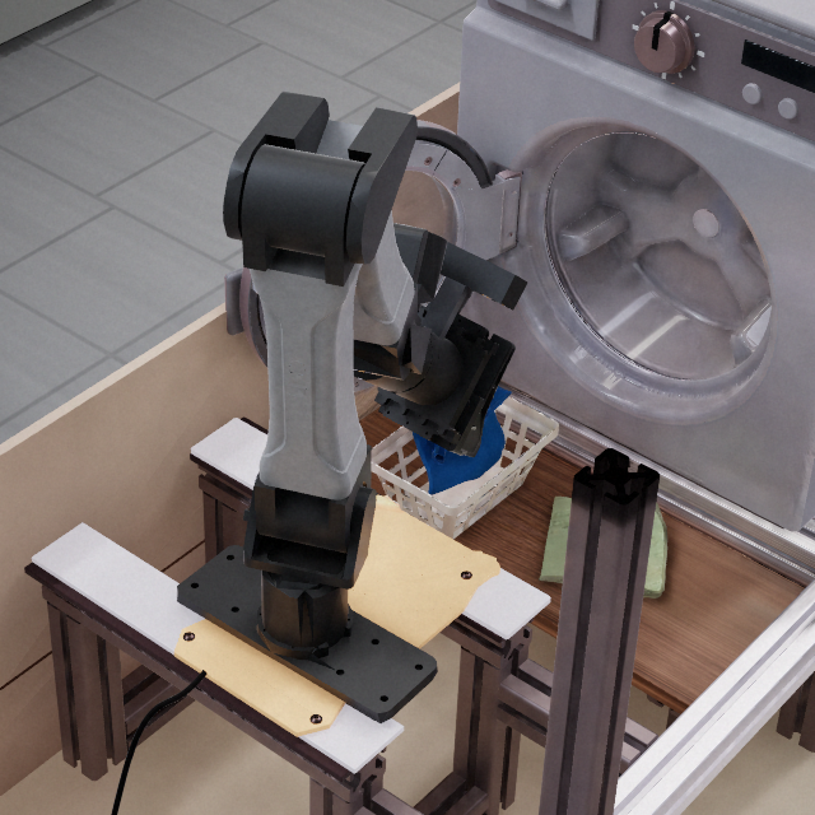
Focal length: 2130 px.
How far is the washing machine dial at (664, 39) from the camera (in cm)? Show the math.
Physical size ≈ 4.7 cm
Edges: (664, 10), (664, 72)
Size in the image = 72 - 10 = 62 px
Depth = focal length · physical size / size in the image = 2130 · 4.7 / 62 = 161.5 cm
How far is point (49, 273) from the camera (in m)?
3.589
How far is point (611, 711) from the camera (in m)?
1.406
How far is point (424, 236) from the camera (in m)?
1.612
